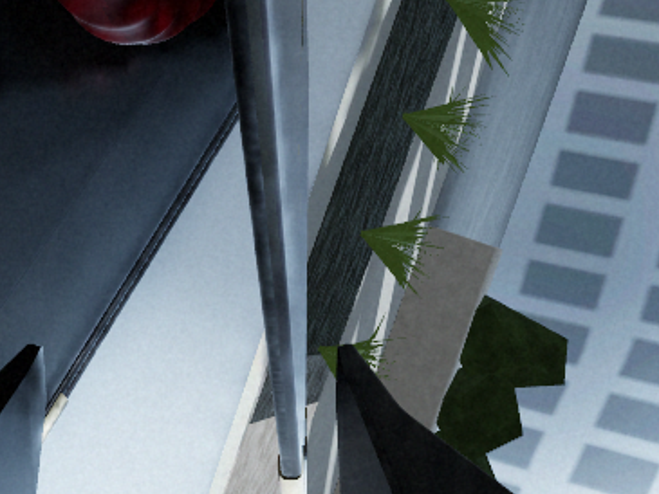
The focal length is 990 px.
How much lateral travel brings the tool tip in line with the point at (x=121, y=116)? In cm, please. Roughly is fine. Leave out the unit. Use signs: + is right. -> -2
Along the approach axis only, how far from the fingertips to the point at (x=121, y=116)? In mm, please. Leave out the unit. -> 74
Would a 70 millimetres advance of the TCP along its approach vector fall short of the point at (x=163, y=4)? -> No
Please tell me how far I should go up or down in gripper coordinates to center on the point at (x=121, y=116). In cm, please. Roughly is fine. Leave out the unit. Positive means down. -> -4
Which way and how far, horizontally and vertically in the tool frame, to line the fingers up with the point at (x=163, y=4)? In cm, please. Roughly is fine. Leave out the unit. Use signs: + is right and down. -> [-1, -6]
